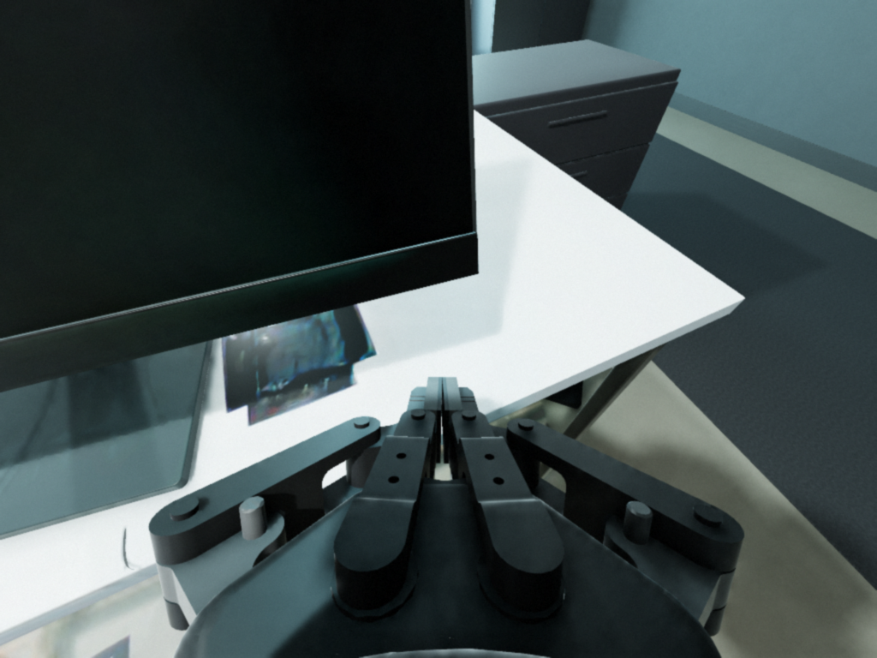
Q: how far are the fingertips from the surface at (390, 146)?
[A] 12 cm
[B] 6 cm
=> A
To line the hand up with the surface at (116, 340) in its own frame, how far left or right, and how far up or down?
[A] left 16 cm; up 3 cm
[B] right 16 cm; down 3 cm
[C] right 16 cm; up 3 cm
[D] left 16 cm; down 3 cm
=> A
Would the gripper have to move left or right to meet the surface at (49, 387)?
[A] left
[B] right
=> A
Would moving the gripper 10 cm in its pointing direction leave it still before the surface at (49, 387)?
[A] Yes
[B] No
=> A
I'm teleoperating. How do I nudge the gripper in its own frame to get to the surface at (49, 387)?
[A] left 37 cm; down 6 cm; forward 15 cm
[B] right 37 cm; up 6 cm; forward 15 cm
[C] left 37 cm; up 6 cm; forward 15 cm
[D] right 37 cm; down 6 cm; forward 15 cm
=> A
